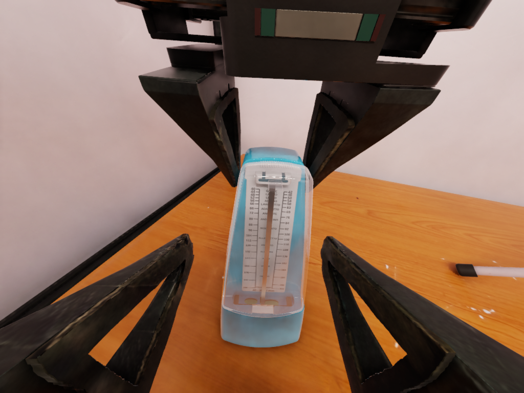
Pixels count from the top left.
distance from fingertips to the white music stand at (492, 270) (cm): 36.8
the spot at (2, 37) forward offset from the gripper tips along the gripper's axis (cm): 16.2
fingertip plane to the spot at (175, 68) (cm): 1.2
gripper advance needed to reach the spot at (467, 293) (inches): 2.2
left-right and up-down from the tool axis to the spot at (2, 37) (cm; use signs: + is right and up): -28.1, 14.1
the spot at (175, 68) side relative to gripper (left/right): left
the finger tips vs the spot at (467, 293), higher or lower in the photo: higher
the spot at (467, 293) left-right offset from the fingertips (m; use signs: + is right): 0.307
